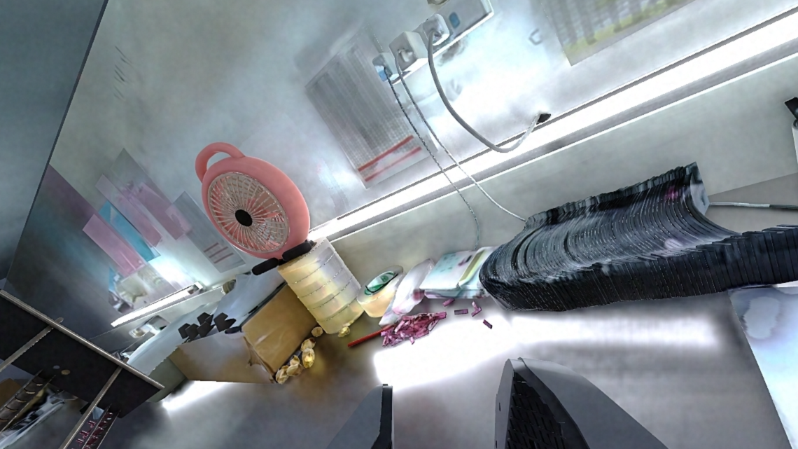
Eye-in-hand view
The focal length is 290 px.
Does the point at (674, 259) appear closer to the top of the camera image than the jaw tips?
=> yes
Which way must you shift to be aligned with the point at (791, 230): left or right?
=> right
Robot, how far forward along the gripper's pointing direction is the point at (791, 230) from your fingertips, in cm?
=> 16.9cm
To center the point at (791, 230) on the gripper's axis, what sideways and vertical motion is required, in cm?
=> right: 30.6cm, then down: 1.8cm
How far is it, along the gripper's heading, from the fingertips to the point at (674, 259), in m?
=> 0.197m
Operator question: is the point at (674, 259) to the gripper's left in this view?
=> no
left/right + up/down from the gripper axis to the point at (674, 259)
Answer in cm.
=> right: 23.9cm, then down: 6.1cm
